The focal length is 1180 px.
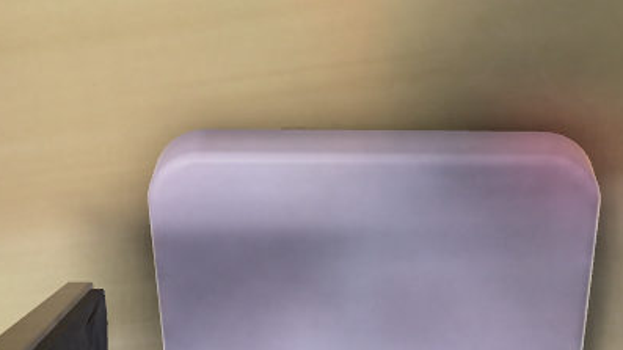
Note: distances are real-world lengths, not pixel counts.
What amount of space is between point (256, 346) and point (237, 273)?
0.01 meters

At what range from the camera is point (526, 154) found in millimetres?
176

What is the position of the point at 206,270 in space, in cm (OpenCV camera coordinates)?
(-1.7, 1.5, 18.9)

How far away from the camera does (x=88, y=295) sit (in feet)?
0.59

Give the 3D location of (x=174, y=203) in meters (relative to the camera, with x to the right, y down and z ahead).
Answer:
(-0.021, 0.004, 0.183)

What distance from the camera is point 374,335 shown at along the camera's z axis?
0.634ft

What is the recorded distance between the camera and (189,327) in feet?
0.64

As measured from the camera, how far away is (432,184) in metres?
0.18

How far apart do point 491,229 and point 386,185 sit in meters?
0.02

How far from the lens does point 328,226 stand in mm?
183

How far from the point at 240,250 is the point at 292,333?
0.059 feet

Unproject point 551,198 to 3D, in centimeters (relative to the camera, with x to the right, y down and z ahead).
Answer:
(3.7, 0.4, 17.9)

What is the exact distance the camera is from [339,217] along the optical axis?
0.18m

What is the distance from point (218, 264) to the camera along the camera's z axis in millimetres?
188

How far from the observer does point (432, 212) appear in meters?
0.18

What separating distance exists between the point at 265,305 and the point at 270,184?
0.074 ft

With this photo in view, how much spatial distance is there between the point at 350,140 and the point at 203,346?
0.144ft
